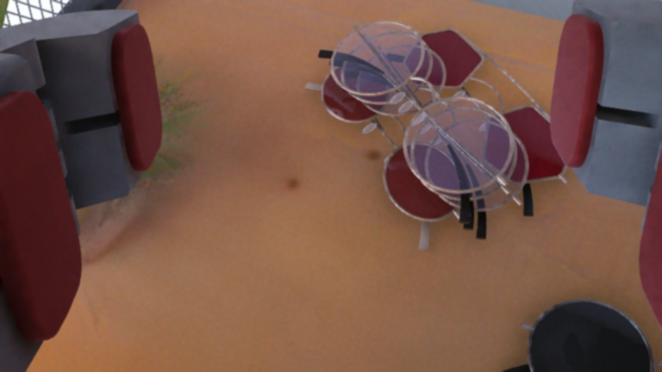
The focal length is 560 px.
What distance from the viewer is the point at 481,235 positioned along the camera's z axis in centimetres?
27.2

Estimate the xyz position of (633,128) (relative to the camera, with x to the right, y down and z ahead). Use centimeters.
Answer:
(5.7, -1.1, 10.5)

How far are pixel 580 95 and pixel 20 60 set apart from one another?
10.0cm

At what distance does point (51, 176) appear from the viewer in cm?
7.6

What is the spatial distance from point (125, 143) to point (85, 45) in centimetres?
2.2

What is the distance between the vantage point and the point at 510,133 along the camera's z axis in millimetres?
258

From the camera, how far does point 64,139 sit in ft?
0.354

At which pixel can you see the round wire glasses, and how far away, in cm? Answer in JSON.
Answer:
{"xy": [456, 163], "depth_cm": 25.6}

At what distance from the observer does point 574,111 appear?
0.384ft

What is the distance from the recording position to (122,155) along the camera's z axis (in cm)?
11.6

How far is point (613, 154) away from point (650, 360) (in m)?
0.167

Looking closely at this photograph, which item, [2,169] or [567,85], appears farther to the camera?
[567,85]

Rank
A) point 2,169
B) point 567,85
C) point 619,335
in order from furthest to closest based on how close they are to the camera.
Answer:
point 619,335 → point 567,85 → point 2,169

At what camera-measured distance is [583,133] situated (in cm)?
11.2

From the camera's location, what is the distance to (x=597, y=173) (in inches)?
4.41

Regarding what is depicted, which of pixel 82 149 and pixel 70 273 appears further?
pixel 82 149

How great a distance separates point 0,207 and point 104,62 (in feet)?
0.178

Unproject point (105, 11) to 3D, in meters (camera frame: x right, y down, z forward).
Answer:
(-0.057, -0.044, 0.141)
